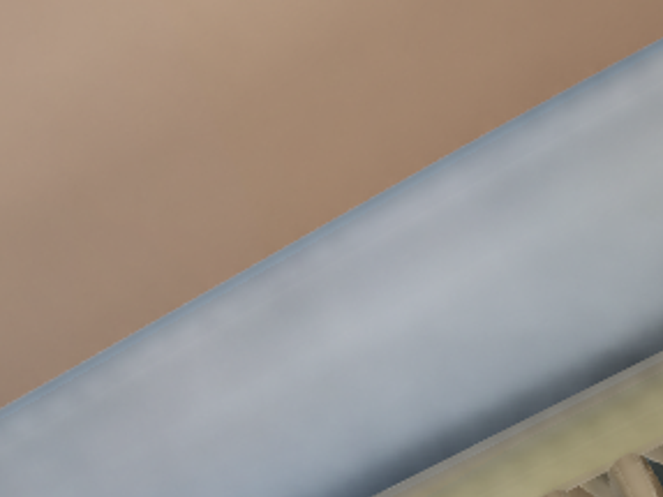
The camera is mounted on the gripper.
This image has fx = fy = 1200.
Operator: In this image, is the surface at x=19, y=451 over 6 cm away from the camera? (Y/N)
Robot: Y
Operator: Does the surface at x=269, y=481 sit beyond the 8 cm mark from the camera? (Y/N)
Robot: Y
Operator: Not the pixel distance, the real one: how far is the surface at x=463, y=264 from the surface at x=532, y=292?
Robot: 0.8 cm
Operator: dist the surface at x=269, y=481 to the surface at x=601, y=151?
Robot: 5.1 cm
